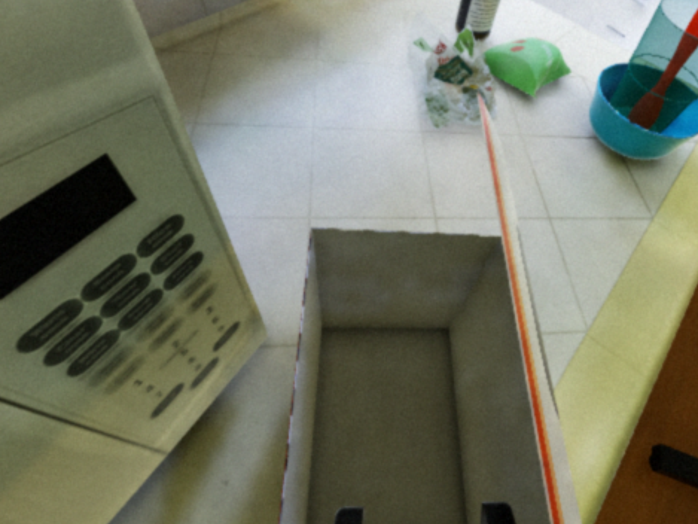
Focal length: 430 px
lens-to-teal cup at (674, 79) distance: 13 inches
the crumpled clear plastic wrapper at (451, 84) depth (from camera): 17 inches
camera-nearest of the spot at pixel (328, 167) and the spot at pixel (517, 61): The spot at pixel (328, 167)
